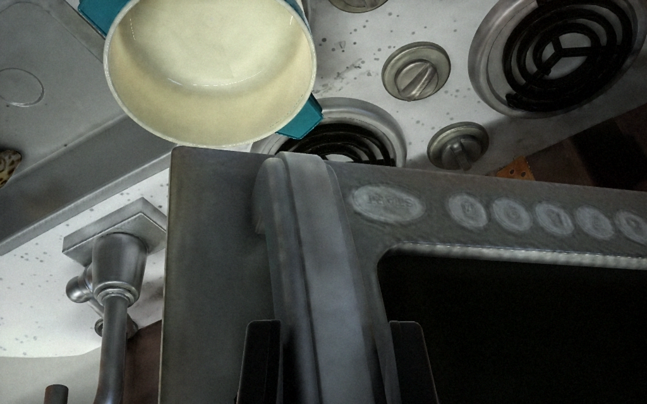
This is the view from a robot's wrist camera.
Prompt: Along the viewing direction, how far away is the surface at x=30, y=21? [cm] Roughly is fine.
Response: 51 centimeters

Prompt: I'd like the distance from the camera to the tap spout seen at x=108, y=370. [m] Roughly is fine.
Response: 0.50 meters

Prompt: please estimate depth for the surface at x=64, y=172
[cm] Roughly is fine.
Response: 59 centimeters

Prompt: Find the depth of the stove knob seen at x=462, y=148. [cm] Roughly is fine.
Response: 55 centimeters

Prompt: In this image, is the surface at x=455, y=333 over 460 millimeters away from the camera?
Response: no

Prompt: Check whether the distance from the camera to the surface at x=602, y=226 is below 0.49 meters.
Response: yes

